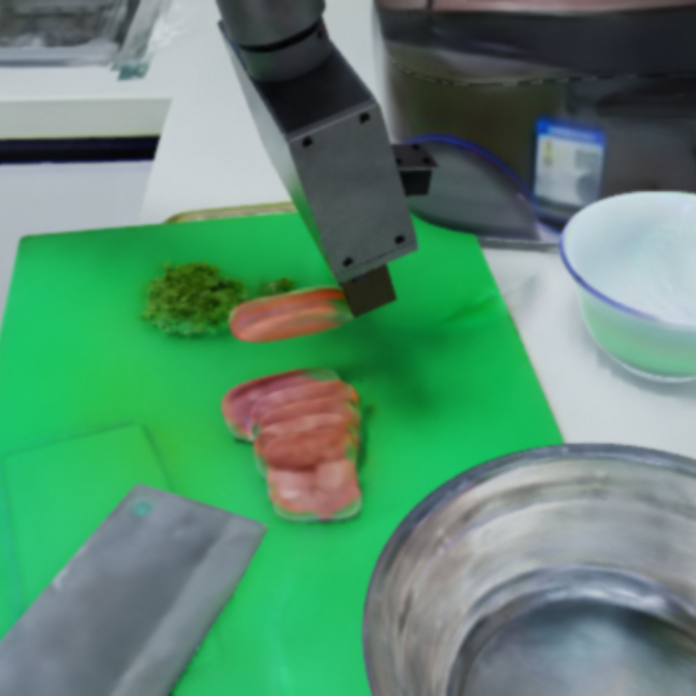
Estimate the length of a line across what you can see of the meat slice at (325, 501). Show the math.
Physical size ~ 4.8 cm
Opposite edges: (273, 504), (361, 499)
Size in pixels = sqrt((361 - 273)**2 + (504 - 499)**2) = 88 px
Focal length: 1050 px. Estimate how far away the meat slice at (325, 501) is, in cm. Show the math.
Distance from the camera = focal length * physical size / size in pixels = 1050 * 4.8 / 88 = 57.3 cm
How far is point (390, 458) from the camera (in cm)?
60.7
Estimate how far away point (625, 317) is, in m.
0.615
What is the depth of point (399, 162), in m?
0.550
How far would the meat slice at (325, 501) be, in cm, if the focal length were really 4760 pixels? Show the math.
Distance from the camera = focal length * physical size / size in pixels = 4760 * 4.8 / 88 = 259.6 cm
